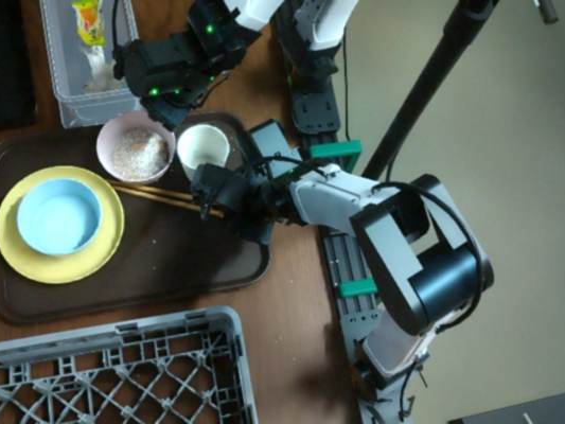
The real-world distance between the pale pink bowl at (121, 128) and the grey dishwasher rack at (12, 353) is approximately 381 millimeters.
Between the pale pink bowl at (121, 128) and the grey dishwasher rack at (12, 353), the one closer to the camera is the grey dishwasher rack.
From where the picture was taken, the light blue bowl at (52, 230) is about 1052 millimeters away.
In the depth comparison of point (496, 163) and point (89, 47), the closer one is point (89, 47).
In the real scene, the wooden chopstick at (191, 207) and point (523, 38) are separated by 1541 millimeters, point to point.
